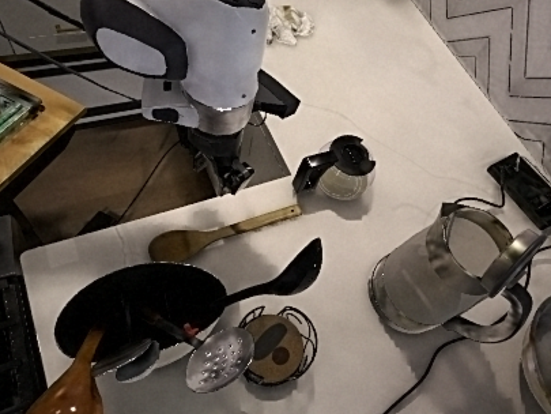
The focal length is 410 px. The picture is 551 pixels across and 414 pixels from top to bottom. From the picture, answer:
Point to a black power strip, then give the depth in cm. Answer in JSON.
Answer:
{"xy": [525, 188], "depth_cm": 91.6}

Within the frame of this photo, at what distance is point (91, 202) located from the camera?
1.735m

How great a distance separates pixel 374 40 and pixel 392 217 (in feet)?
1.828

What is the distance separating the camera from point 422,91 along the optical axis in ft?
3.456

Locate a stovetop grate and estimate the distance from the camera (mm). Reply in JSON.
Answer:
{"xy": [19, 362], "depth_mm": 585}

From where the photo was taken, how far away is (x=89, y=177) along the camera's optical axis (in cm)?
178.7

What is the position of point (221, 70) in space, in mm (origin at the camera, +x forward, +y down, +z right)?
(408, -134, -52)

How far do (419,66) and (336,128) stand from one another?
1.203 ft

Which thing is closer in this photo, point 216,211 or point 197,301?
point 197,301

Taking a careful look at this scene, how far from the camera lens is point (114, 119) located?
1.948 m

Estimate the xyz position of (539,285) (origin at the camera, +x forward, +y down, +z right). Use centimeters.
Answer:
(82.5, 16.7, 56.1)

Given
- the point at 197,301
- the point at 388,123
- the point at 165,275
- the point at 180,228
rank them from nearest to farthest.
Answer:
the point at 165,275, the point at 197,301, the point at 180,228, the point at 388,123

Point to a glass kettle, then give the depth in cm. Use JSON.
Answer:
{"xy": [438, 277], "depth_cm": 56.6}

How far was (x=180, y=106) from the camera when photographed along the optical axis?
1.536 feet

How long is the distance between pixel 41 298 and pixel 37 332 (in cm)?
5.3

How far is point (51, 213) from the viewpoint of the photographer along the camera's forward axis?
5.524ft

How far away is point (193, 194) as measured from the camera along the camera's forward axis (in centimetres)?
183.3

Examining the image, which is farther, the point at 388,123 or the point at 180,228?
the point at 388,123

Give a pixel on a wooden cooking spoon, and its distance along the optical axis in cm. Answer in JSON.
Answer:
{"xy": [182, 244], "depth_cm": 73.2}

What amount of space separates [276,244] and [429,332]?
1.076 feet

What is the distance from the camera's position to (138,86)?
206.5 cm
